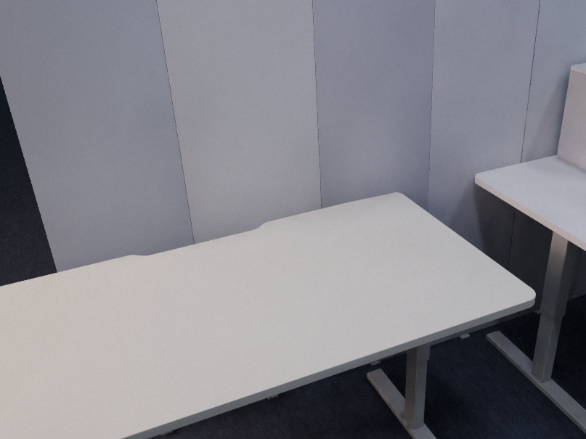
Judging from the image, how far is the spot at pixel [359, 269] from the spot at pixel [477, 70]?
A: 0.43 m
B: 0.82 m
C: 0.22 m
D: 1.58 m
B: 0.82 m
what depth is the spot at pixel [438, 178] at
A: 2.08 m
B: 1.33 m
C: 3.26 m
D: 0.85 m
A: 2.08 m
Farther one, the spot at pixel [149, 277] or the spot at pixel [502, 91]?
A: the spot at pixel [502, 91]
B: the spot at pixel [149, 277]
A: the spot at pixel [502, 91]
